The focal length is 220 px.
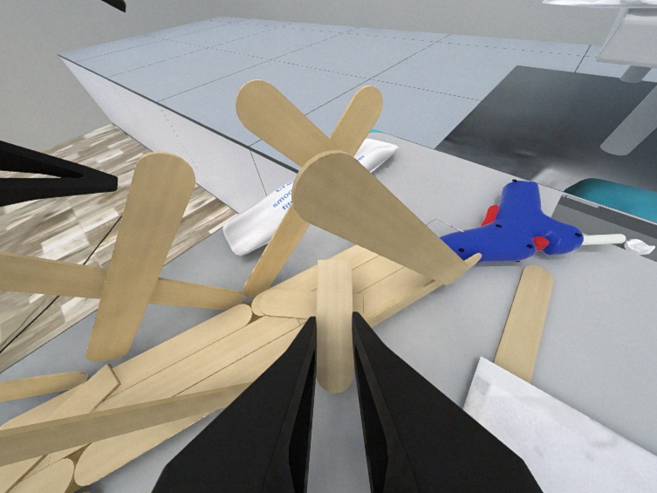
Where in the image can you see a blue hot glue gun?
[523, 228]

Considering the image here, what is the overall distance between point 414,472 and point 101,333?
0.538 ft

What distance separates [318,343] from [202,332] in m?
0.09

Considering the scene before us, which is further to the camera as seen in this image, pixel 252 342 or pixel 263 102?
pixel 252 342

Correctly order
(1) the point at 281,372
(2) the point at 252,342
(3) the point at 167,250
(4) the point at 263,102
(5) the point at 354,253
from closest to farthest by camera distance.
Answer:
(1) the point at 281,372
(4) the point at 263,102
(3) the point at 167,250
(2) the point at 252,342
(5) the point at 354,253

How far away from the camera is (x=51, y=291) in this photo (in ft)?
0.32

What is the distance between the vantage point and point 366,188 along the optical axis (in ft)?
0.19

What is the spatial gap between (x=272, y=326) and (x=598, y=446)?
17.6 centimetres

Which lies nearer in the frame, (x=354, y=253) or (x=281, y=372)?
(x=281, y=372)

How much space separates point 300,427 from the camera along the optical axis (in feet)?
0.27

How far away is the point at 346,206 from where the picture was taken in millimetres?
59

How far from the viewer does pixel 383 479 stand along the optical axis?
0.232 ft

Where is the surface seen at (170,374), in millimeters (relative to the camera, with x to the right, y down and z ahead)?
(-93, 76, 132)

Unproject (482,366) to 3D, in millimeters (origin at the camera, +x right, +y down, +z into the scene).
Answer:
(91, 70, 130)

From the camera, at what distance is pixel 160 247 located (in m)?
0.10

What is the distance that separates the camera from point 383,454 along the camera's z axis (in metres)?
0.07

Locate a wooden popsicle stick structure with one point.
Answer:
(108,422)

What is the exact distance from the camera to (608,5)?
15.5 cm

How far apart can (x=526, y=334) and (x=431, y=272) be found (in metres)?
0.09
